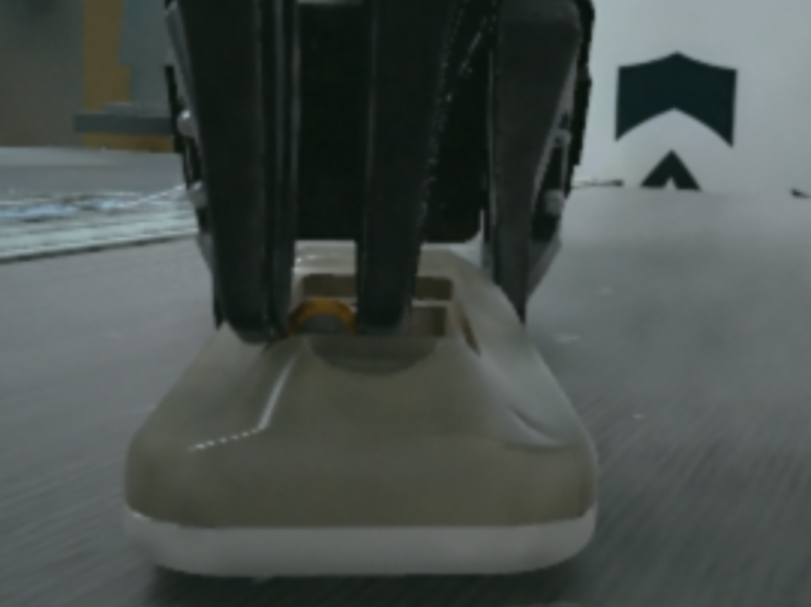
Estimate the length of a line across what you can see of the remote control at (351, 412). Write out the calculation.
Physical span ~ 4.6 cm
Edge pixels: (150, 415), (572, 410)
Span in pixels = sqrt((572 - 150)**2 + (415 - 410)**2) = 422 px
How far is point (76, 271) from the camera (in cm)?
33.4
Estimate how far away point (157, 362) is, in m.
0.220
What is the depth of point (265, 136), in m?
0.120
